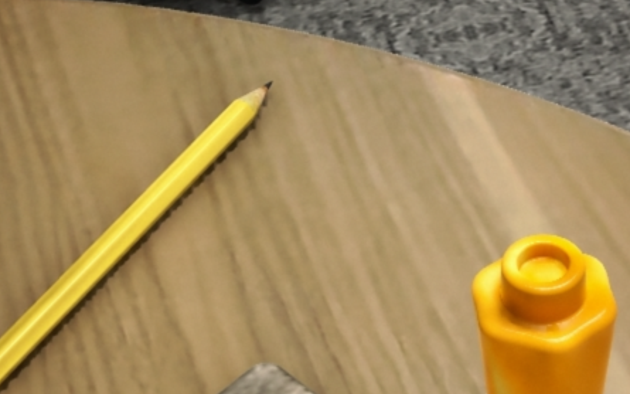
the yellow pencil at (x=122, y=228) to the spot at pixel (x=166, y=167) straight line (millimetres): 32
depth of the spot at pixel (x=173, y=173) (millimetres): 433
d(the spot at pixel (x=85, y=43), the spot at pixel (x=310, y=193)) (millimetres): 101
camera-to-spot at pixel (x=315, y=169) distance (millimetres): 439
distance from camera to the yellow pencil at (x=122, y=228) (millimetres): 419
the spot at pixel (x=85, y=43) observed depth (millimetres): 491
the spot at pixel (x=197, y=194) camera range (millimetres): 436
